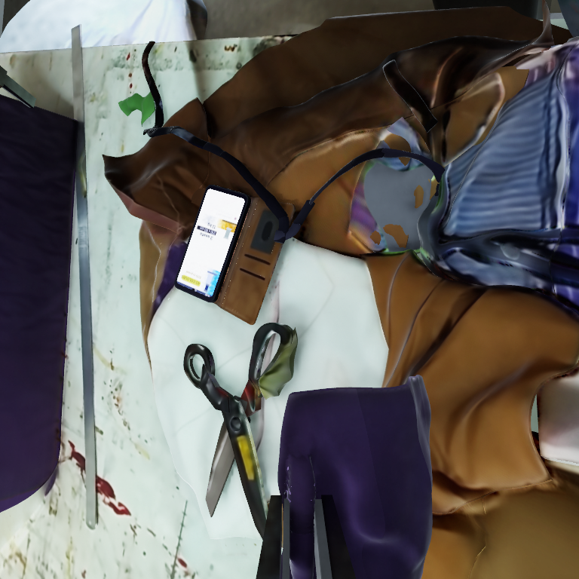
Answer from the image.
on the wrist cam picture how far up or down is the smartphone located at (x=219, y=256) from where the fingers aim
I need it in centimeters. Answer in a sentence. In the end effector frame, the vertical misalignment between the approach axis and the smartphone located at (x=219, y=256) is 10.1 centimeters up.
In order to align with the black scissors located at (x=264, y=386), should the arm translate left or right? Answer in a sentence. To line up with the black scissors located at (x=264, y=386), the gripper must shift left.
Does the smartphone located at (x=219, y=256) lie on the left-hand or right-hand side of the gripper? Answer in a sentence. The lateral correction needed for the smartphone located at (x=219, y=256) is to the left.
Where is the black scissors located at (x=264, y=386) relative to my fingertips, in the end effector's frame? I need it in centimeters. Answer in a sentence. In the end effector's own frame, reaching the black scissors located at (x=264, y=386) takes a move of 3.4 centimeters left, 5.8 centimeters down and 31.5 centimeters forward.
